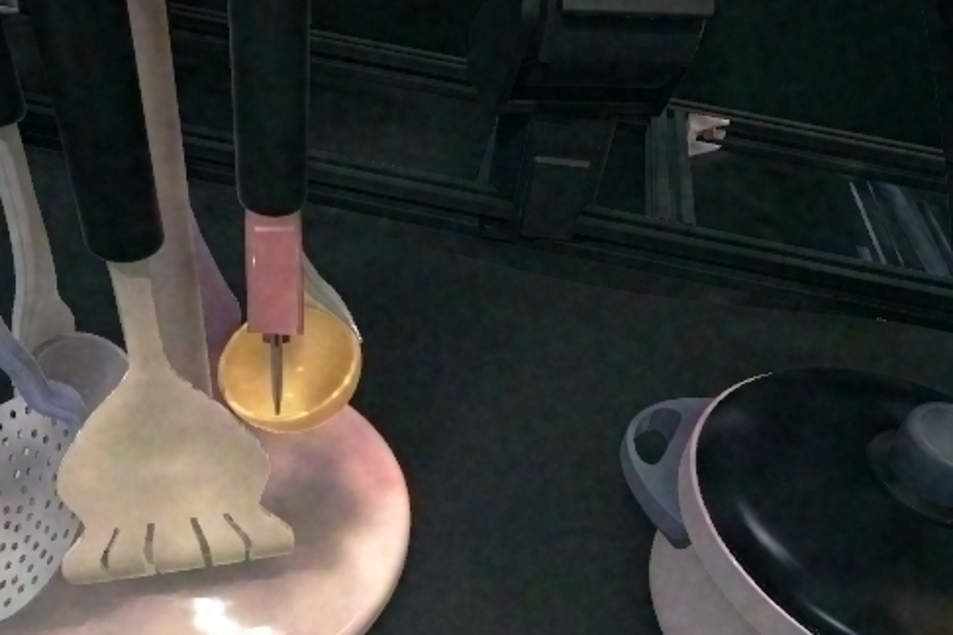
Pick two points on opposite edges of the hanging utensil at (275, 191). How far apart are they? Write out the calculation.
Actual size ≈ 1.3 cm
Edges: (237, 191), (307, 191)
Size in the image = 307 - 237 = 70 px
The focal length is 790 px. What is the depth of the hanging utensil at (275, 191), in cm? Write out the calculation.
Depth = focal length · actual size / size in the image = 790 · 1.3 / 70 = 14.7 cm
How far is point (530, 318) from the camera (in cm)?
35.4
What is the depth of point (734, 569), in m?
0.192
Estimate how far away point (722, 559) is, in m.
0.195
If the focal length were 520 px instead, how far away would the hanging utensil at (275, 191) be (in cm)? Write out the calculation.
Depth = focal length · actual size / size in the image = 520 · 1.3 / 70 = 9.7 cm
